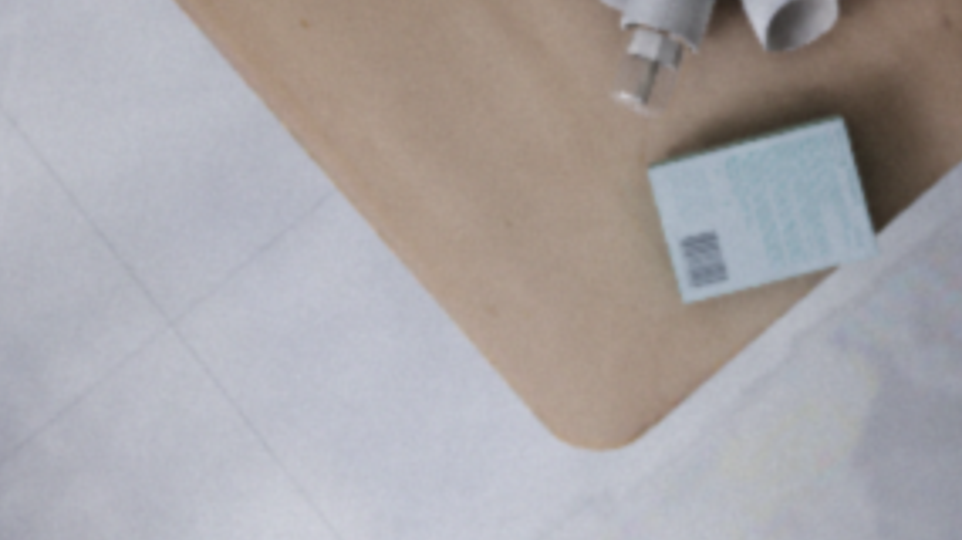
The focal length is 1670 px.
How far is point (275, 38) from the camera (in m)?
0.88
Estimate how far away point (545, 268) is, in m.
0.87
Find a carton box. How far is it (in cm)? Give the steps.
Pixel: (767, 214)
Opposite edges: (665, 234), (860, 183)
Size in the image = sqrt((860 - 665)^2 + (234 - 183)^2) = 202 px
Physical size: about 10.0 cm
Distance = focal length * physical size / size in the image = 1670 * 10.0 / 202 = 82.7 cm
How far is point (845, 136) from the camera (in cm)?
81.9
